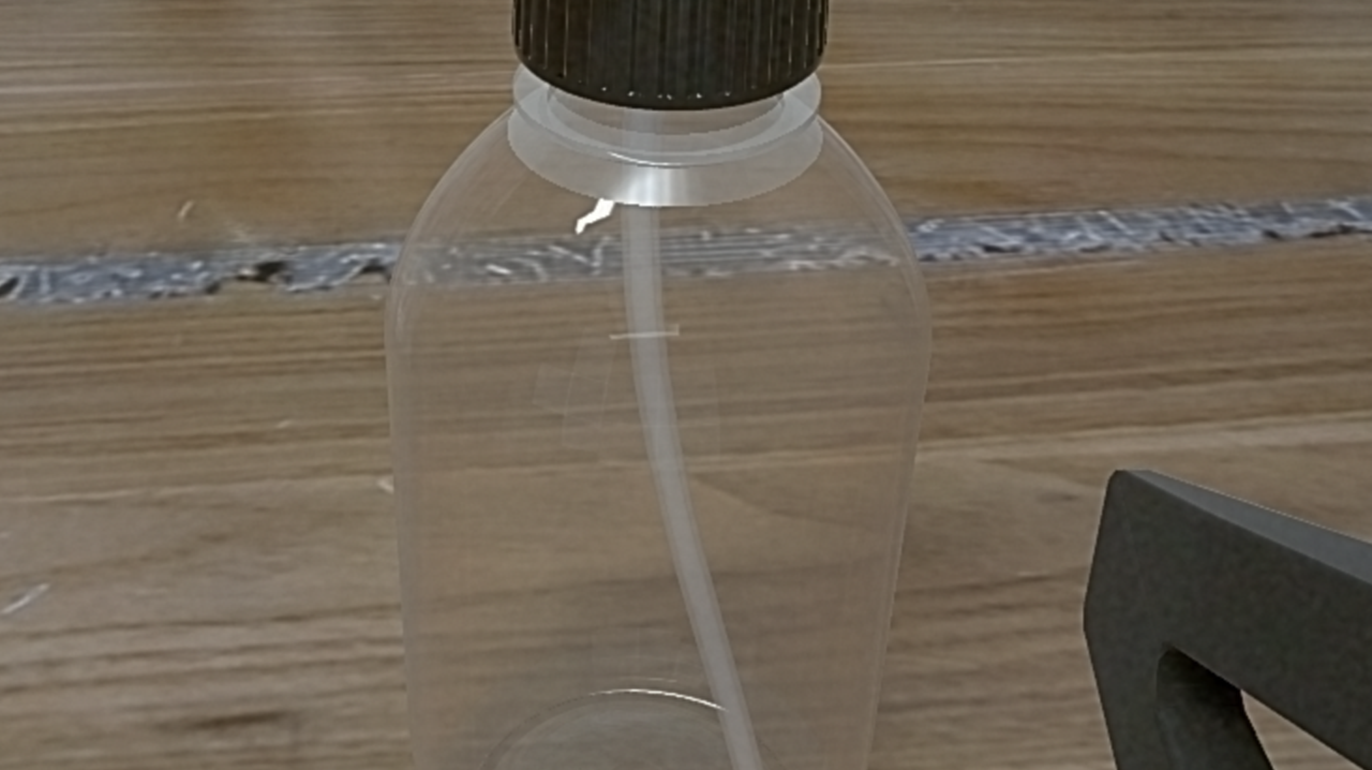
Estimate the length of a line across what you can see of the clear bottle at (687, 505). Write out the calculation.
Actual span ≈ 5.8 cm
Edge pixels: (397, 533), (910, 485)
Apparent span = √((910 - 397)² + (533 - 485)²) = 515 px
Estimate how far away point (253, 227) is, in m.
0.375
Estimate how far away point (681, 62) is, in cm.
14.8
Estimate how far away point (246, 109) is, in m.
0.425
